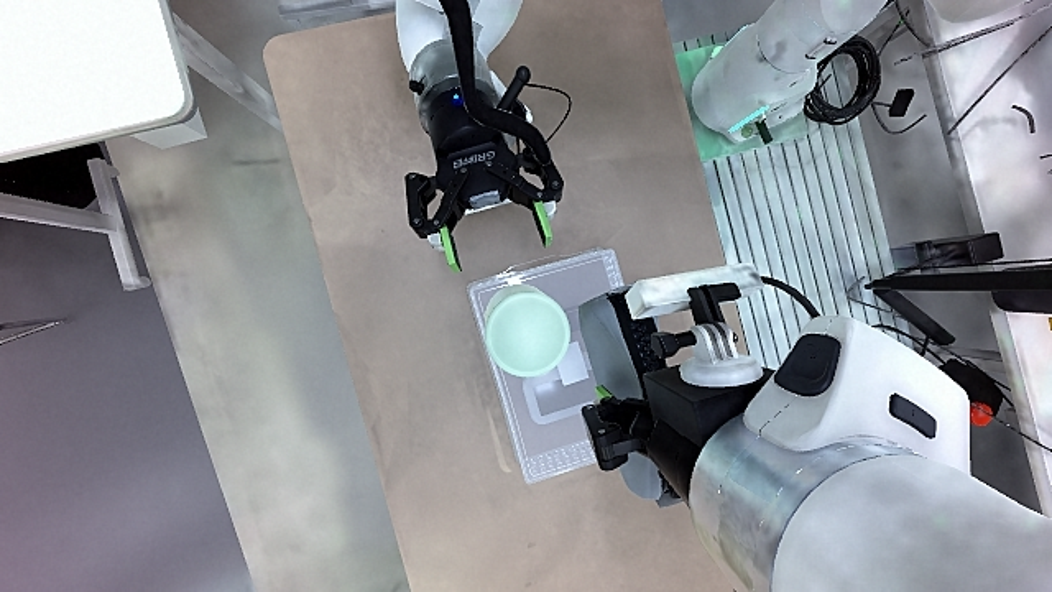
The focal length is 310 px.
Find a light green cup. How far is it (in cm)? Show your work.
Pixel: (520, 331)
Edges: (485, 330), (570, 330)
Apparent size = 570 - 485 = 85 px
Physical size ≈ 6.5 cm
Distance from the camera = focal length · physical size / apparent size = 310 · 6.5 / 85 = 23.7 cm
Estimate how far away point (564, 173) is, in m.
0.469
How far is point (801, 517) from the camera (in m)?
0.100
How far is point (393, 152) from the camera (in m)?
0.453
